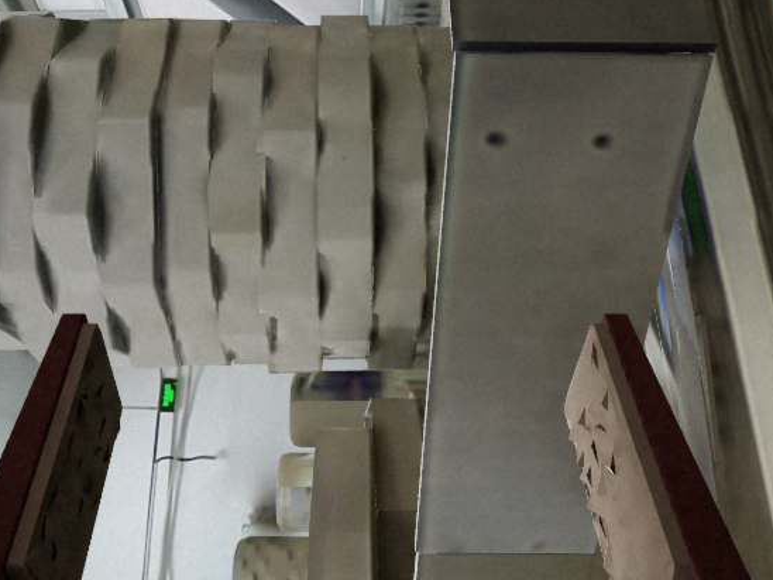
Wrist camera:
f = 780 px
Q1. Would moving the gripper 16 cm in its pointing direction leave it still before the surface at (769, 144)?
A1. yes

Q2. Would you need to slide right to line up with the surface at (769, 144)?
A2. yes

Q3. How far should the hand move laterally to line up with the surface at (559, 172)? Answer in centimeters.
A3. 4.7 right

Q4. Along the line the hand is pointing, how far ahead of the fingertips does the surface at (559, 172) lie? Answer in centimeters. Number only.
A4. 5.3

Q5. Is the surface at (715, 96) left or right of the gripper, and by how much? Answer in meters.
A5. 0.235 right

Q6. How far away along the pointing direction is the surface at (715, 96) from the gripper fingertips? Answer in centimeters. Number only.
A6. 33.7

